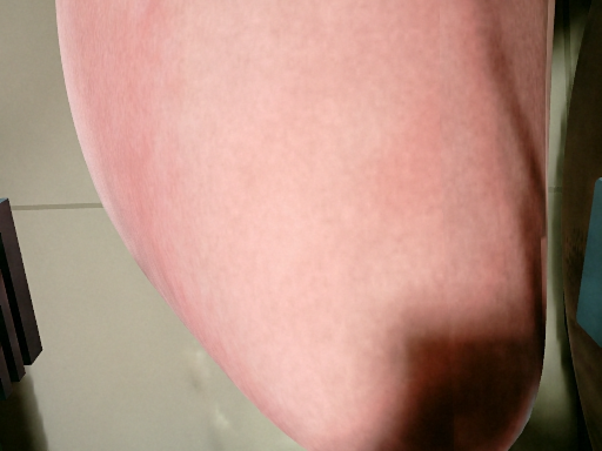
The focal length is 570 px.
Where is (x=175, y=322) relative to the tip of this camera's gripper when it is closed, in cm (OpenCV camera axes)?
(-9.7, 6.9, 36.1)

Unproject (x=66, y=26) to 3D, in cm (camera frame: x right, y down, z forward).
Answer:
(-5.2, -4.4, 12.7)

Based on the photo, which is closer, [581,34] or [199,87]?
[199,87]

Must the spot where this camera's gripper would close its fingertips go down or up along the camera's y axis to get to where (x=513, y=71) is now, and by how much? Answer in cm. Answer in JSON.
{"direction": "up", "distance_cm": 2.5}

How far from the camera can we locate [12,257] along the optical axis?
0.078 meters

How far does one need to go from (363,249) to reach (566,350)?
0.381 m

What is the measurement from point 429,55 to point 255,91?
0.021 metres

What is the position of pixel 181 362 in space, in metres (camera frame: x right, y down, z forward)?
(-0.092, 0.106, 0.442)

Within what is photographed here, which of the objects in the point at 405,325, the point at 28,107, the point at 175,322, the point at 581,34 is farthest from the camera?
the point at 28,107

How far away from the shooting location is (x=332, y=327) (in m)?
0.062

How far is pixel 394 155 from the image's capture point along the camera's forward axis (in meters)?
0.064

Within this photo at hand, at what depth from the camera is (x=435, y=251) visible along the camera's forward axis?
6.3 centimetres

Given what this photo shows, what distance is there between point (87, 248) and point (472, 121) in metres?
0.437

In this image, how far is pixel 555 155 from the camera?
1.300ft

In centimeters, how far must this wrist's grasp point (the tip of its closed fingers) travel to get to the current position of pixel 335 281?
2.0

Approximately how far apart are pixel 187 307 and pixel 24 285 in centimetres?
2.3

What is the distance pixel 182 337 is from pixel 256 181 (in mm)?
396

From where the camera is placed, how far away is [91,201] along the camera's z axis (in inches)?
18.11

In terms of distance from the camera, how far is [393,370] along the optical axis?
2.39 inches

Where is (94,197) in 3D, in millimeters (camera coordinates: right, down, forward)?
(-166, -22, 460)

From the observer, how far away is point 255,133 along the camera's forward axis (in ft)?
0.223

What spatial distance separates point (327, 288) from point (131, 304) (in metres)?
0.416

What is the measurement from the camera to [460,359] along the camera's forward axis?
62mm

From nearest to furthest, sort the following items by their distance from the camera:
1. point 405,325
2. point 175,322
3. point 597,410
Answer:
1. point 405,325
2. point 597,410
3. point 175,322

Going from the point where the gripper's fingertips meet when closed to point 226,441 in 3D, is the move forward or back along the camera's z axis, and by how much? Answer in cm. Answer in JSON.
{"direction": "forward", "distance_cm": 35.1}

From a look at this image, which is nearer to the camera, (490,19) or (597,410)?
(490,19)

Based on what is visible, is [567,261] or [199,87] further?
[567,261]
